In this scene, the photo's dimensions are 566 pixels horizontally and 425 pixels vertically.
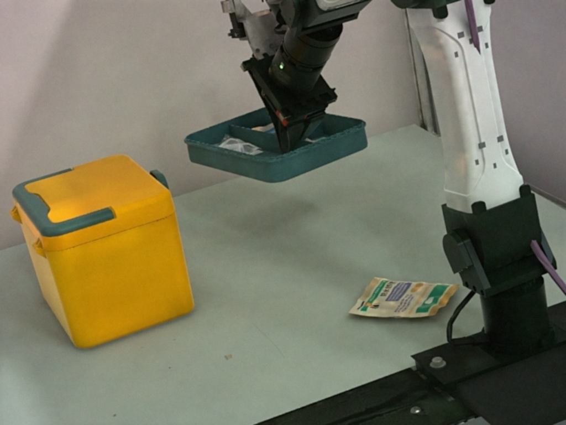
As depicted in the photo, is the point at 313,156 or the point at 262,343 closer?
the point at 262,343

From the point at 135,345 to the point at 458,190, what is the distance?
0.452m

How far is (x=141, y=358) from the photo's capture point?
1.393 metres

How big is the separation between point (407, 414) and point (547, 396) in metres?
0.130

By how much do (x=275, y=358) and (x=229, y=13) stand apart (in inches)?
17.38

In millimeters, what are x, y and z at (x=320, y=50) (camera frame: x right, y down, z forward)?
(42, -182, 1409)

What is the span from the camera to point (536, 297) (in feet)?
3.869

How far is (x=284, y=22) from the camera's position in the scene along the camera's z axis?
145.5 cm

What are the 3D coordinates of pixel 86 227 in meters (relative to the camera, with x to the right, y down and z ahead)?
(-0.218, 0.016, 1.395)

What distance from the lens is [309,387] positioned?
1260mm

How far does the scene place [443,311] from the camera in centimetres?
136.0

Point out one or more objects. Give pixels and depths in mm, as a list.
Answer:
- yellow medicine kit box (136, 257): 1427 mm

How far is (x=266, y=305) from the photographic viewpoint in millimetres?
1460

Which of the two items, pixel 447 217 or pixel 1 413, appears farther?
pixel 1 413

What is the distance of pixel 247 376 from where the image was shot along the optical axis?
4.289 feet

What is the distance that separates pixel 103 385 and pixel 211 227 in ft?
1.406

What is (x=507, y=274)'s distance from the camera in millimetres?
1188

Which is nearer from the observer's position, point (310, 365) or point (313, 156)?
point (310, 365)
